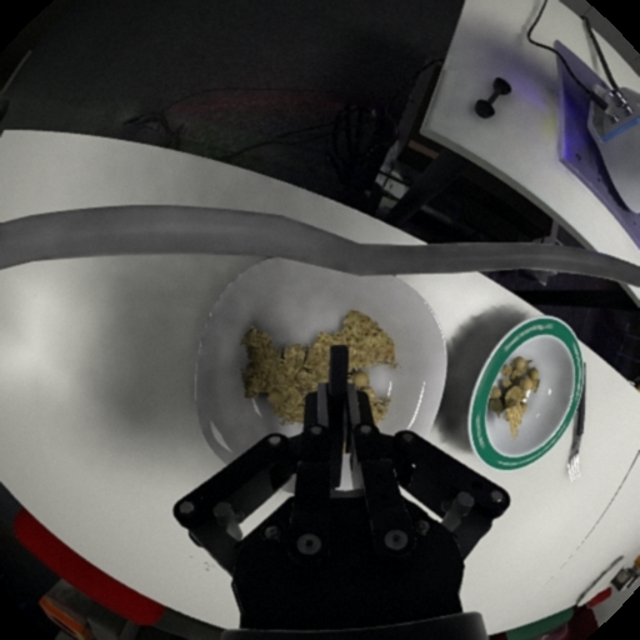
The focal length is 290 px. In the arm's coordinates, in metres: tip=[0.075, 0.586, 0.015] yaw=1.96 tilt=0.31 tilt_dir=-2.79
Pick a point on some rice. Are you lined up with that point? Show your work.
Rice: pixel (264, 374)
Spot straight below the gripper: (329, 363)
Gap right in the image ≈ -0.058 m
Gap up in the image ≈ -0.011 m
Image right, in the arm's axes = (cos(yaw), sin(yaw)) = (cos(1.96), sin(1.96)) = (-0.379, 0.925)
Image up, in the arm's axes = (-sin(yaw), cos(yaw)) = (-0.925, -0.379)
Move = gap right * image right + gap up * image up = -0.058 * (-0.379, 0.925) + (-0.011) * (-0.925, -0.379) = (0.032, -0.049) m
New position = tip + move = (0.075, 0.586) + (0.032, -0.049) = (0.107, 0.537) m
Distance to move = sqrt(0.032^2 + (-0.049)^2) = 0.059 m
Lined up (within 0.02 m)? 0.059 >= 0.02, so no
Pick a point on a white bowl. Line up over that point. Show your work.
White bowl: pixel (540, 423)
Spot straight below the gripper: (329, 363)
Gap right in the image ≈ 0.244 m
Gap up in the image ≈ -0.077 m
Image right, in the arm's axes = (cos(yaw), sin(yaw)) = (cos(1.96), sin(1.96)) = (-0.379, 0.925)
Image up, in the arm's axes = (-sin(yaw), cos(yaw)) = (-0.925, -0.379)
Move = gap right * image right + gap up * image up = 0.244 * (-0.379, 0.925) + (-0.077) * (-0.925, -0.379) = (-0.021, 0.255) m
New position = tip + move = (0.075, 0.586) + (-0.021, 0.255) = (0.054, 0.841) m
Distance to move = sqrt((-0.021)^2 + 0.255^2) = 0.256 m
Lined up to begin with (within 0.02 m)? 0.256 >= 0.02, so no
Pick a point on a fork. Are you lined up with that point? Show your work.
Fork: pixel (580, 421)
Spot straight below the gripper: (329, 363)
Gap right in the image ≈ 0.357 m
Gap up in the image ≈ -0.104 m
Image right, in the arm's axes = (cos(yaw), sin(yaw)) = (cos(1.96), sin(1.96)) = (-0.379, 0.925)
Image up, in the arm's axes = (-sin(yaw), cos(yaw)) = (-0.925, -0.379)
Move = gap right * image right + gap up * image up = 0.357 * (-0.379, 0.925) + (-0.104) * (-0.925, -0.379) = (-0.039, 0.370) m
New position = tip + move = (0.075, 0.586) + (-0.039, 0.370) = (0.036, 0.956) m
Distance to move = sqrt((-0.039)^2 + 0.370^2) = 0.372 m
Lined up (within 0.02 m)? 0.372 >= 0.02, so no
